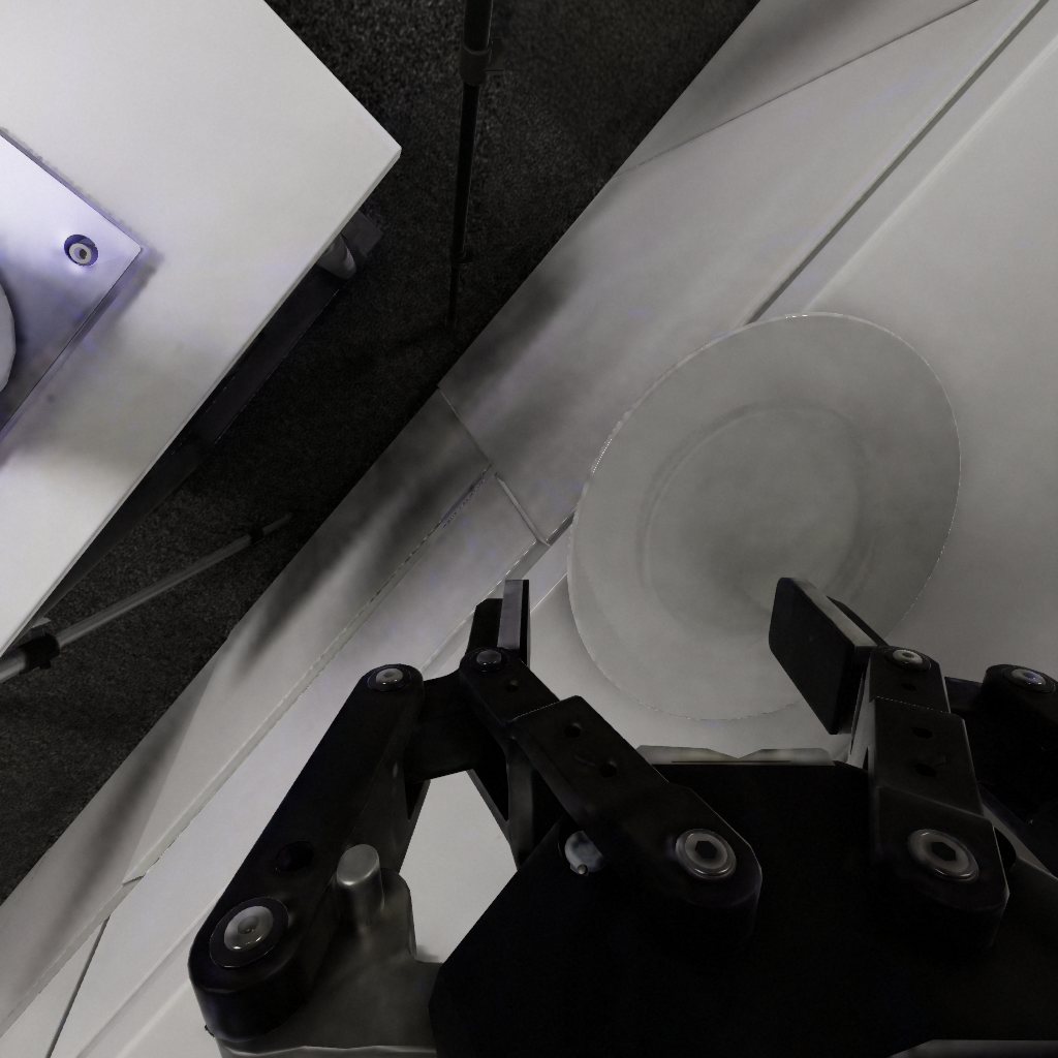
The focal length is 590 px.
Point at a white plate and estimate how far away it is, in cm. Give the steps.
Pixel: (829, 432)
Edges: (584, 644), (941, 383)
Size in pixels = √((941 − 584)² + (644 − 383)²) = 442 px
Physical size ≈ 24.0 cm
Depth = focal length × physical size / size in pixels = 590 × 24.0 / 442 = 32.0 cm
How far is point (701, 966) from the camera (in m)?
0.062
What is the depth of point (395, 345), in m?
1.107
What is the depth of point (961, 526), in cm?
39.1
